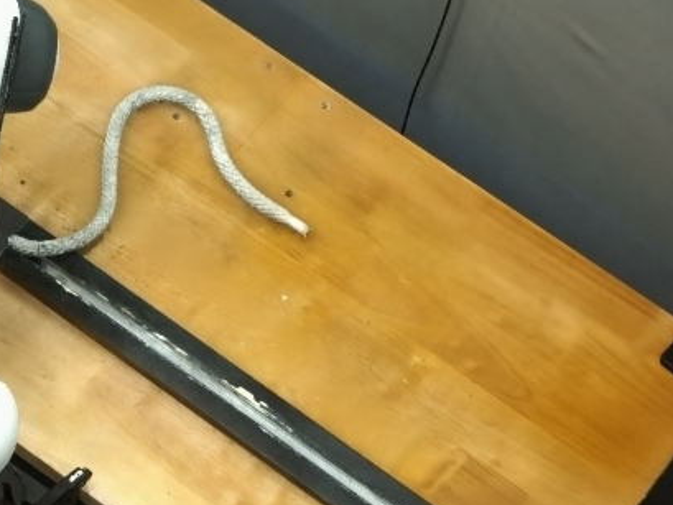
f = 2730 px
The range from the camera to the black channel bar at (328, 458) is 2.90 meters.
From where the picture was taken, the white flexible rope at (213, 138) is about 3.09 meters away.
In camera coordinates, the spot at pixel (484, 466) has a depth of 2.95 meters.
